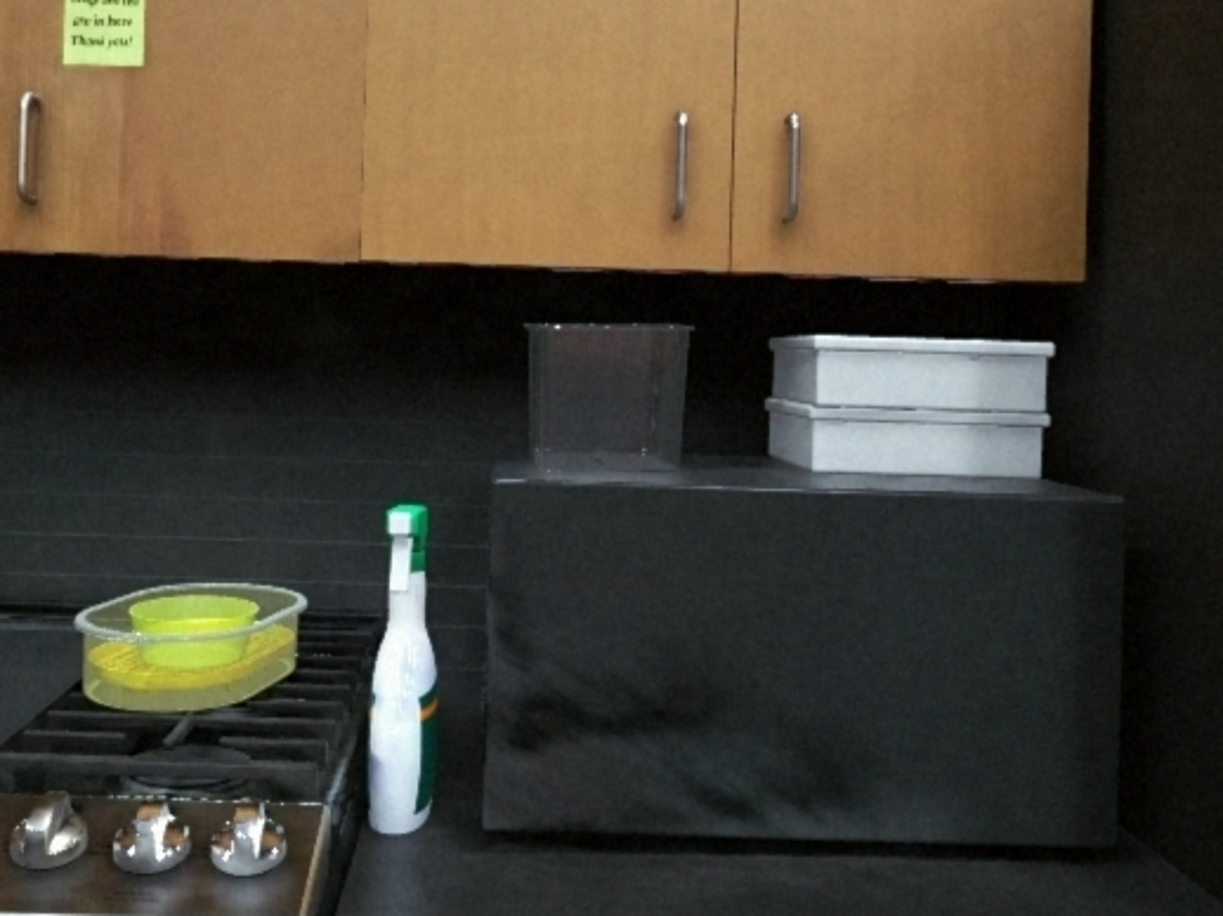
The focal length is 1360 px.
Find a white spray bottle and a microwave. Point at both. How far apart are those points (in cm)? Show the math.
White spray bottle: pixel (414, 761), depth ≈ 118.5 cm
Microwave: pixel (919, 655), depth ≈ 115.4 cm
Offset across the image ≈ 44.2 cm
Depth offset = 118.5 - 115.4 = 3.1 cm
Straight-line distance = sqrt(offset across the image^2 + depth offset^2) = sqrt(44.2^2 + 3.1^2) = 44.3 cm
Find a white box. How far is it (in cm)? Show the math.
Position in the image: (855, 381)
Edges: (774, 369), (1045, 378)
Size in the image = sqrt((1045 - 774)^2 + (378 - 369)^2) = 271 px
Physical size ≈ 28.0 cm
Depth = focal length * physical size / size in the image = 1360 * 28.0 / 271 = 140.5 cm
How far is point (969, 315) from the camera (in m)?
1.605
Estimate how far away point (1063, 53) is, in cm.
130.9
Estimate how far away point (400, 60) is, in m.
1.307
